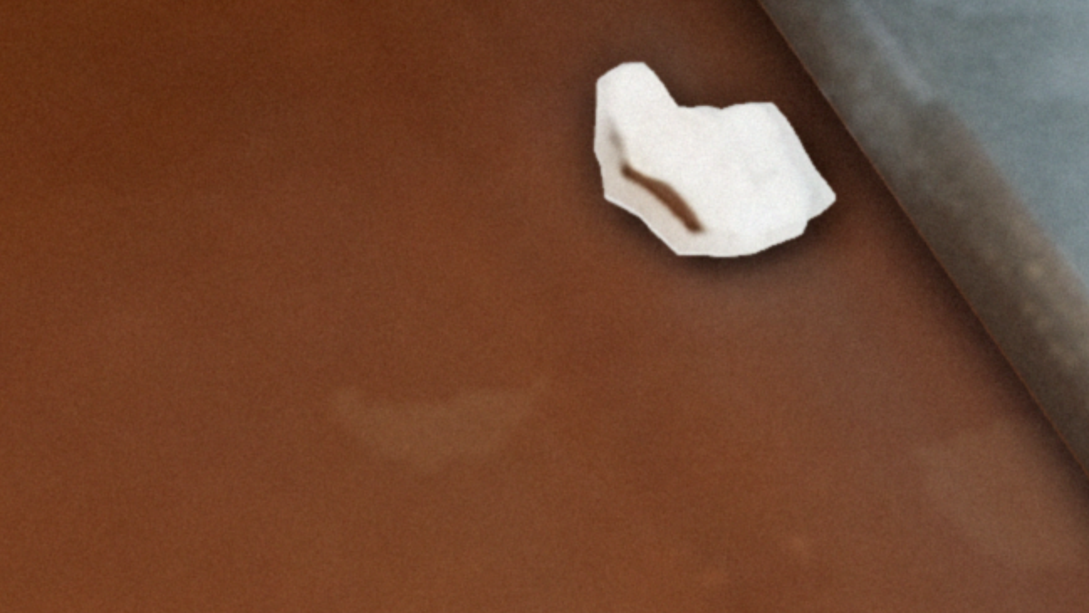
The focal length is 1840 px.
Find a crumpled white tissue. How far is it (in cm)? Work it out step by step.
Pixel: (707, 158)
Endpoints: (596, 138), (823, 210)
Size in the image = √((823 − 596)² + (210 − 138)²) = 238 px
Physical size ≈ 4.1 cm
Distance from the camera = focal length × physical size ÷ size in the image = 1840 × 4.1 ÷ 238 = 31.7 cm
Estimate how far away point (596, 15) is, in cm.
34.6
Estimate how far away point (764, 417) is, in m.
0.310
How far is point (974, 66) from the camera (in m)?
0.309
